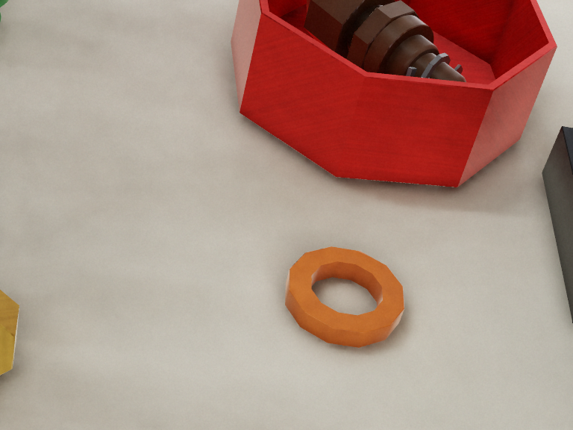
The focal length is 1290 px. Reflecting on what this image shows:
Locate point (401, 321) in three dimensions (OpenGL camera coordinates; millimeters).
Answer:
(31, -28, -344)

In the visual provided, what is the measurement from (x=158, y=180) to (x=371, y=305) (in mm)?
72

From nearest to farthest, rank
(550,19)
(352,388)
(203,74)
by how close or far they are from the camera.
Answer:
(352,388) < (203,74) < (550,19)

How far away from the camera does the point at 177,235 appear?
1.155 ft

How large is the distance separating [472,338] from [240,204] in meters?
0.08

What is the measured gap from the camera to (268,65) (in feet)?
1.25

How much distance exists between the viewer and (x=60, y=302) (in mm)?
325

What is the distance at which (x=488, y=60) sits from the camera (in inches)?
17.32

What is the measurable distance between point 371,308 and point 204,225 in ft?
0.17

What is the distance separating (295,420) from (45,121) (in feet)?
0.41

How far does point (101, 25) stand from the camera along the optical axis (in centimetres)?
42.0

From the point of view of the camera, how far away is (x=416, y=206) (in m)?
0.38

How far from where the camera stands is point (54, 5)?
42.3 cm

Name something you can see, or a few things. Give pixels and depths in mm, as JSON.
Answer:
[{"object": "big washer", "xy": [336, 264], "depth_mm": 348}]

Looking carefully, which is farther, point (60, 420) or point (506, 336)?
point (506, 336)

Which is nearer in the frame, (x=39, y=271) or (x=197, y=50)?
(x=39, y=271)

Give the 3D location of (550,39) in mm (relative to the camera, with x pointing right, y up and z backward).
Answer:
(81, 54, -393)

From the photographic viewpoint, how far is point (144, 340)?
32.1cm
